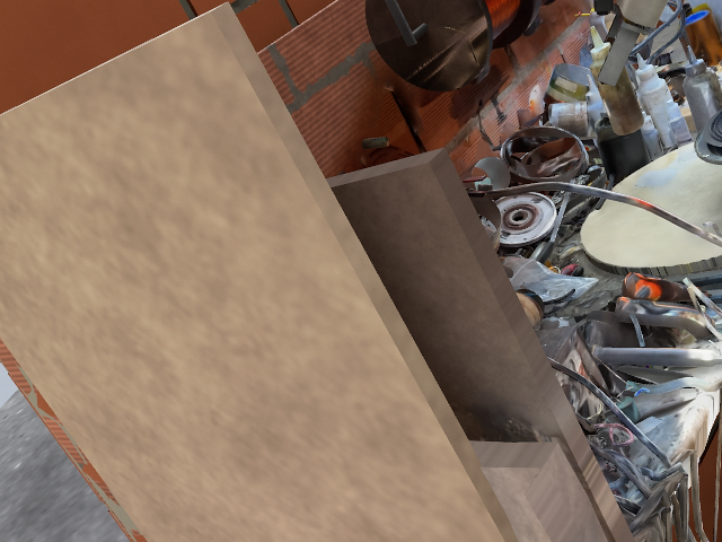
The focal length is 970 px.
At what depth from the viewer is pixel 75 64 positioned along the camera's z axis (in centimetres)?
108.2

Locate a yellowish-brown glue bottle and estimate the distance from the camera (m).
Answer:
(617, 105), 1.334 m

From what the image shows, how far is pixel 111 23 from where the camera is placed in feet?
3.674

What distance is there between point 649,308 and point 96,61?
662 millimetres

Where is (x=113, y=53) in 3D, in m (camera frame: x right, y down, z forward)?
(-0.284, -0.249, 1.118)

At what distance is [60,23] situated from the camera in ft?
3.526

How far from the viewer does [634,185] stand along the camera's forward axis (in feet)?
4.494

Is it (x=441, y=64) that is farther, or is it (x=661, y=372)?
(x=441, y=64)

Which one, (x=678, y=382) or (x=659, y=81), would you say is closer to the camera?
(x=678, y=382)

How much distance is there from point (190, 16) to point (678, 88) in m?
0.801

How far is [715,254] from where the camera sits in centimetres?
109.5

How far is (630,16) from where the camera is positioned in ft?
4.026

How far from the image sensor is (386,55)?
4.570 feet

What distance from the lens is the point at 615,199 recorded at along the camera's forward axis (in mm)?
991

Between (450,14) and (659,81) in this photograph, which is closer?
(450,14)

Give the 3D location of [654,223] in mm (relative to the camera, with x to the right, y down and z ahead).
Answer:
(375, -61, 1238)

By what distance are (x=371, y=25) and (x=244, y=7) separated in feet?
0.652

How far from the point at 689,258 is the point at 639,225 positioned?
0.476 ft
